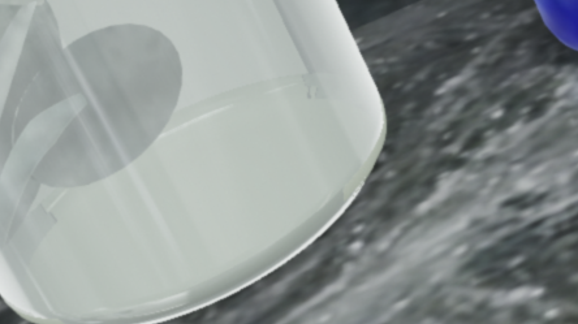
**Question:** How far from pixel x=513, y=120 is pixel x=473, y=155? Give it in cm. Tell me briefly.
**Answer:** Best guess: 1.0 cm.

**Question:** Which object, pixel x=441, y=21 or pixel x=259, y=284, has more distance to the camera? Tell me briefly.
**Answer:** Pixel x=441, y=21 is more distant.

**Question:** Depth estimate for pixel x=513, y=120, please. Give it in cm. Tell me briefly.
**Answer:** Maybe 37.0 cm.

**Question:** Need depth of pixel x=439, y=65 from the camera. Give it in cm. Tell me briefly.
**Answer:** I'd say 40.2 cm.

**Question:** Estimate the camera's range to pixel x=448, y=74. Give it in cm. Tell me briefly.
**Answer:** Close to 39.6 cm.

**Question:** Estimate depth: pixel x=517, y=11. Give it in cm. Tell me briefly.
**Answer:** 40.7 cm, roughly.

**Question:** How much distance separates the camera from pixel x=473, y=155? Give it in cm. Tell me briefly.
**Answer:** Maybe 36.5 cm.

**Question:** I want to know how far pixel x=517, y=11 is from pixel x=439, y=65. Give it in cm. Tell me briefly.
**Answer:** About 1.9 cm apart.

